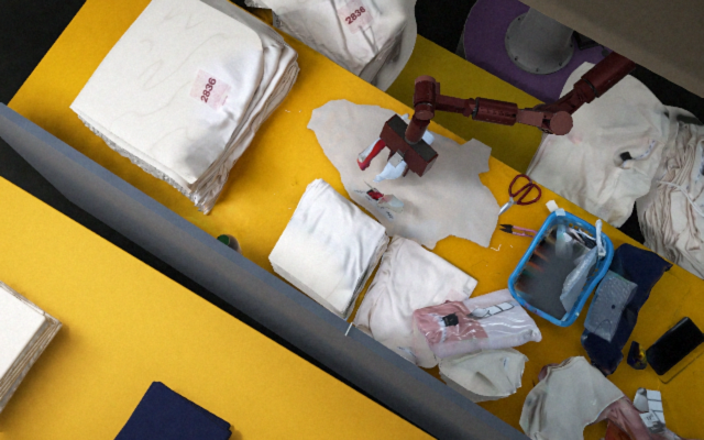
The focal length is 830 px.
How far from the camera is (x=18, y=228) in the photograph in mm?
2353

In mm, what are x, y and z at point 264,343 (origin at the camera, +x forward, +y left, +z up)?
(2286, 241, -340)

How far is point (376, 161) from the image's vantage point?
242.3 centimetres

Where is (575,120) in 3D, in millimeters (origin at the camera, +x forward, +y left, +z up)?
(2702, -728, 324)

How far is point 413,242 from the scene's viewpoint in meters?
2.359

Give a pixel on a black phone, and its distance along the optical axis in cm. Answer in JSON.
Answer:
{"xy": [683, 332], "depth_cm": 231.3}

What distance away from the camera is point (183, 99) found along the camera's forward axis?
7.537 feet

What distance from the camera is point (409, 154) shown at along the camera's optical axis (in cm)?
221.8

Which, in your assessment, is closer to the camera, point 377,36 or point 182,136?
point 182,136

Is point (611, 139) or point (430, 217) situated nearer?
point (430, 217)

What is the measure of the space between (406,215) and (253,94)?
55.3cm

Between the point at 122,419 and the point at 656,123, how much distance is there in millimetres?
1862

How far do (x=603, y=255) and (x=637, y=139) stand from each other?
564 mm

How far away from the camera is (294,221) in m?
2.186

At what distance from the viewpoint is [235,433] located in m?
2.223

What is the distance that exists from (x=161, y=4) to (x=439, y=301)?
1.168 metres

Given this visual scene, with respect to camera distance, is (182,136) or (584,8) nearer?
(584,8)

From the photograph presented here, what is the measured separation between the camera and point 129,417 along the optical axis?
87.66 inches

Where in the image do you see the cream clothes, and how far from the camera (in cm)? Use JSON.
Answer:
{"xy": [545, 409], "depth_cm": 213.5}

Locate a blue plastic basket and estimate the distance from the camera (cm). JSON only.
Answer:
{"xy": [606, 261], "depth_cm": 227.3}
